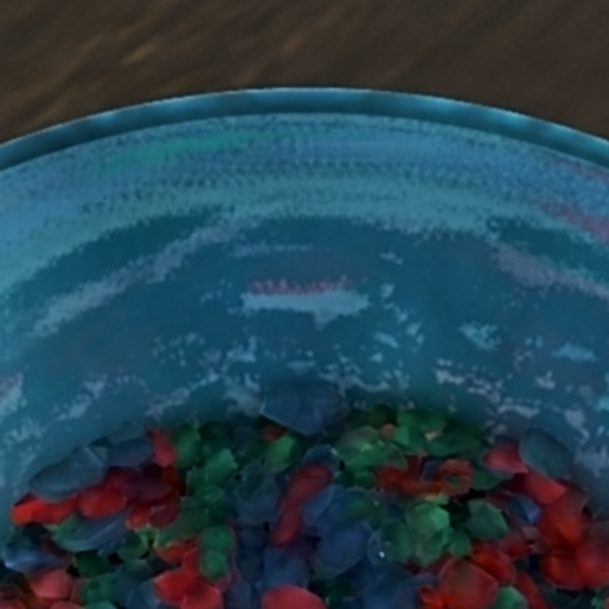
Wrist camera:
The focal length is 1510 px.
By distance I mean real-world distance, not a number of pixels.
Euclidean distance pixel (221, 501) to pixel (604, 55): 4.4 inches.
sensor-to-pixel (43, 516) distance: 8.0 inches.
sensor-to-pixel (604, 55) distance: 10.3 inches.
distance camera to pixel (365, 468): 8.0 inches.
